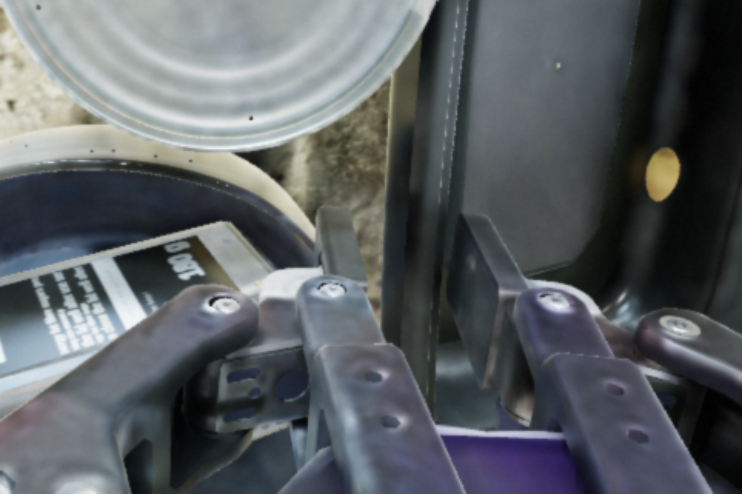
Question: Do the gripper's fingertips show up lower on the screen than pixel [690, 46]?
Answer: Yes.

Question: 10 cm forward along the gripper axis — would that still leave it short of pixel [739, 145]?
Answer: No.

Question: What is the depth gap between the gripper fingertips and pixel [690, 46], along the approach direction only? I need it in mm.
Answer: It's 94 mm.

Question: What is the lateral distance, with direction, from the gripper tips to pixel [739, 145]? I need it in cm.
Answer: For pixel [739, 145]: 11.8 cm right.

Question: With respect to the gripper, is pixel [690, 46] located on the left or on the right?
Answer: From what I can see, right.

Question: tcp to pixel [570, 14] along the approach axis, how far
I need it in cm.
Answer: 6.8 cm or so.

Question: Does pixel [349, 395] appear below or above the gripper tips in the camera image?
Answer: In the camera image, pixel [349, 395] is below the gripper tips.

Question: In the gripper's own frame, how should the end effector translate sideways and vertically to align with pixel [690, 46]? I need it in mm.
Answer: Move 106 mm right and 29 mm up.

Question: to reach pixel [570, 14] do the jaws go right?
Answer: Yes.

